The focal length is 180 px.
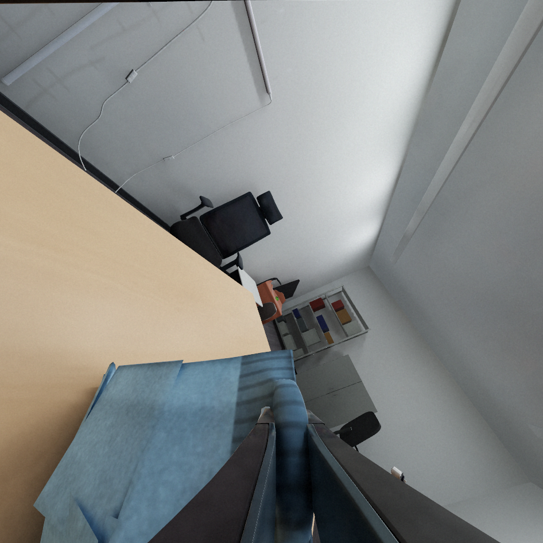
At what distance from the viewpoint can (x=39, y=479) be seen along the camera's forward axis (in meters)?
0.156

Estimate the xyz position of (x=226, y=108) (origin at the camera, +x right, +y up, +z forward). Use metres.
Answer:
(-0.311, 1.107, 1.190)

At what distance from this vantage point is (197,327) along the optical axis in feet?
1.450

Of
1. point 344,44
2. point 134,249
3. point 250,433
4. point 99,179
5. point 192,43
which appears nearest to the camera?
point 250,433

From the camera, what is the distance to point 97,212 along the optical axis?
313 mm

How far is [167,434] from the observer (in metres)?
0.100

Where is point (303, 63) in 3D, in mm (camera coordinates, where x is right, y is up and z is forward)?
(195, 1341, 1135)

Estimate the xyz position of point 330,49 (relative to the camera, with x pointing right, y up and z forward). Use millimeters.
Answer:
(363, 1415, 1122)

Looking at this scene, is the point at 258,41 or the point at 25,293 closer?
the point at 25,293

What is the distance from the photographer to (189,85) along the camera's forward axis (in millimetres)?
1047

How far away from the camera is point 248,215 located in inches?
69.14

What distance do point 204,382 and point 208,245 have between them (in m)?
1.595

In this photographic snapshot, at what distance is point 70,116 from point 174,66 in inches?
26.02

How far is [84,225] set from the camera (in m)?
0.281

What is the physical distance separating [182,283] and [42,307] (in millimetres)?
264

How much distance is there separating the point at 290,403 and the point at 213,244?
179.3cm

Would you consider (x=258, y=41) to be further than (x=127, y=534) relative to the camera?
Yes

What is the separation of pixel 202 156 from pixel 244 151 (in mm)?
338

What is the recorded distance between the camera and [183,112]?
113.7 cm

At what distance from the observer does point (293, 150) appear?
1577 millimetres

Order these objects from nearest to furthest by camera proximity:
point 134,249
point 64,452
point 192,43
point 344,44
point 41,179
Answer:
point 64,452, point 41,179, point 134,249, point 192,43, point 344,44

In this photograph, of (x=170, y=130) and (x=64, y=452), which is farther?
(x=170, y=130)

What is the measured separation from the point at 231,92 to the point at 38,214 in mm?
1409
